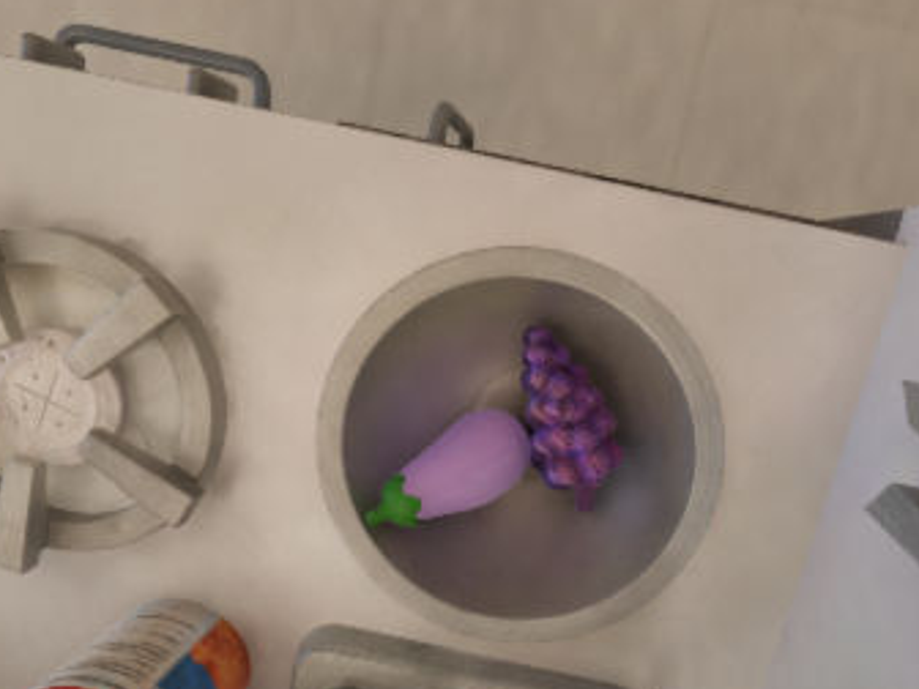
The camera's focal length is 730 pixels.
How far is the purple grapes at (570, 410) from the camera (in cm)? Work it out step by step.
Actual span ≈ 7.8 cm
Edges: (561, 344), (585, 513)
Apparent span = √((585 − 561)² + (513 − 344)²) = 171 px
Depth = focal length × actual span / apparent span = 730 × 7.8 / 171 = 33.3 cm
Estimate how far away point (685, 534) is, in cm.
29.5
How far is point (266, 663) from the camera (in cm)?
32.5
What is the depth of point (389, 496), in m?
0.30
